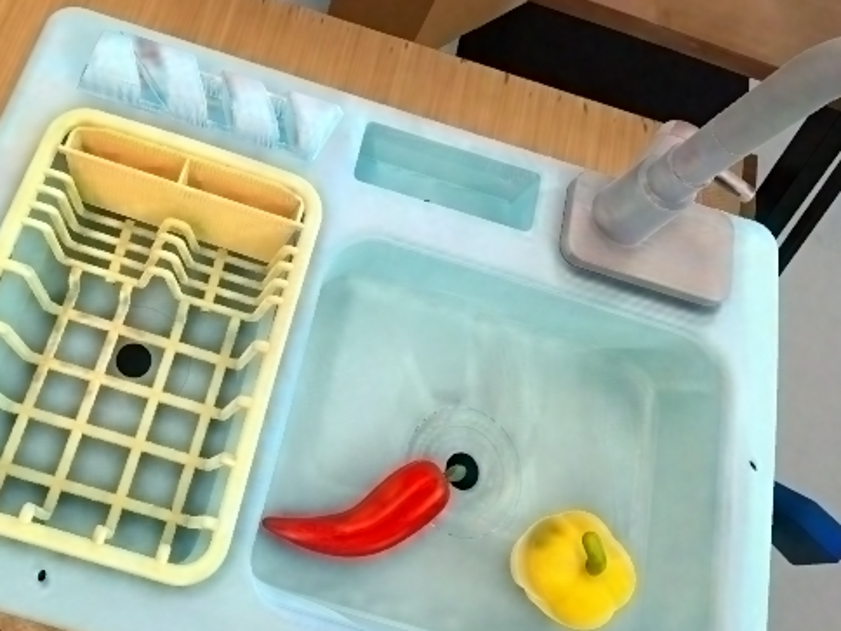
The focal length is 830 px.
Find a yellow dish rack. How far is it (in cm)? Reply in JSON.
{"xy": [258, 200], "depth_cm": 39.7}
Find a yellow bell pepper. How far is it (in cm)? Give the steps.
Position in the image: (553, 557)
Edge pixels: (535, 604), (611, 534)
Span in pixels = √((611 − 535)² + (604 − 534)²) = 103 px
Physical span ≈ 4.6 cm
Distance = focal length × physical span / span in pixels = 830 × 4.6 / 103 = 37.1 cm
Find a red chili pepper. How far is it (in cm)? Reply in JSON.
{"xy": [391, 508], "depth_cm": 37.9}
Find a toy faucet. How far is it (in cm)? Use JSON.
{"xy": [669, 235], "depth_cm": 40.6}
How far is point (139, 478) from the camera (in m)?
0.386
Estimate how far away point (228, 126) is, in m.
0.392
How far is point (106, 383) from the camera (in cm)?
39.0
